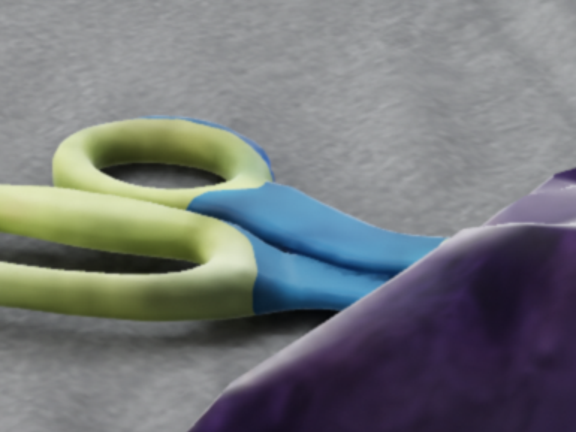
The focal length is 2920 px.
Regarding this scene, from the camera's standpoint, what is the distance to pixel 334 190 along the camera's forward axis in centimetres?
60.4

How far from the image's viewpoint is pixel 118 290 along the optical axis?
1.773 ft

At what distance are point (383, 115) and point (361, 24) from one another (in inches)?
2.11

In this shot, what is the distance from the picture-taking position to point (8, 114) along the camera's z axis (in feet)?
2.10

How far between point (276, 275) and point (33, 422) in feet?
0.19

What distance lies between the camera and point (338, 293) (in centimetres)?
54.8

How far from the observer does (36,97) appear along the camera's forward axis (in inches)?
25.62

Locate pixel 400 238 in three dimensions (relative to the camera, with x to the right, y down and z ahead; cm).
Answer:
(2.2, 0.4, 56.2)

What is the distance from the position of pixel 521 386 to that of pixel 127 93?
29.5 cm

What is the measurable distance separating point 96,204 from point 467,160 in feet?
0.29

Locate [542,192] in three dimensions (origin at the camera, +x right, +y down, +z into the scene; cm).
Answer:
(4.1, -0.4, 46.9)

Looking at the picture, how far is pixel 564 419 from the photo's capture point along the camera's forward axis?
36.1cm

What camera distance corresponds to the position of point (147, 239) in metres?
0.56

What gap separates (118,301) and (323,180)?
81 mm

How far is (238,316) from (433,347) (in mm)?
171

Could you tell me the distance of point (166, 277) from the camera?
541 millimetres

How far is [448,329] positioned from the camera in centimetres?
37.8

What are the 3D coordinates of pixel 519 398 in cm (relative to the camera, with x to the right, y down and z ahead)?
(2.9, 2.3, 36.5)
